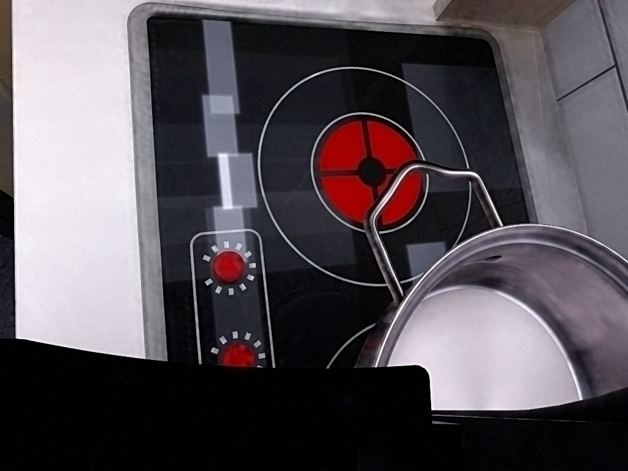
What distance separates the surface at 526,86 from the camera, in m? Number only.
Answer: 0.231
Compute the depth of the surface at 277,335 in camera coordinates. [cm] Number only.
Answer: 16.4
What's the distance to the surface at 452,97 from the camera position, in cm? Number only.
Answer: 21.0
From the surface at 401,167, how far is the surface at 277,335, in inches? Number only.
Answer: 3.8
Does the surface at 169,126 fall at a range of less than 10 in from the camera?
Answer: yep
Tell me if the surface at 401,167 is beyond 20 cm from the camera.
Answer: nope
